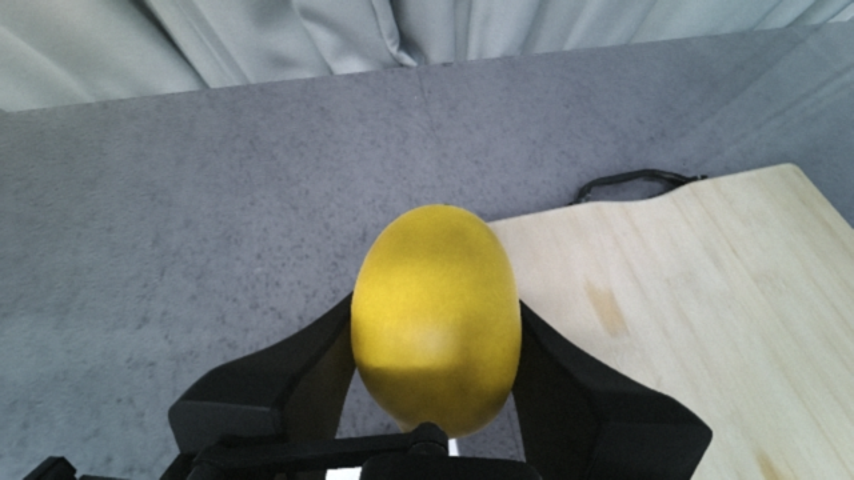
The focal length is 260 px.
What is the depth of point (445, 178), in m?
0.225
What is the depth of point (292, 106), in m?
0.251
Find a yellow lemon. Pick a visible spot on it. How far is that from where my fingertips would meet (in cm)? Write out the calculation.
Where the fingertips would meet: pixel (434, 305), depth ≈ 12.5 cm
Yellow lemon: pixel (407, 358), depth ≈ 7.3 cm
Forward = object depth - fingertip depth = 7.3 - 12.5 = -5.2 cm
Right of the fingertips ≈ -0.9 cm
Down from the fingertips ≈ 0.2 cm
Total distance = sqrt(forward^2 + right^2 + down^2) = sqrt((-5.2)^2 + (-0.9)^2 + 0.2^2) = 5.3 cm
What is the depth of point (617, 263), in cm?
17.9
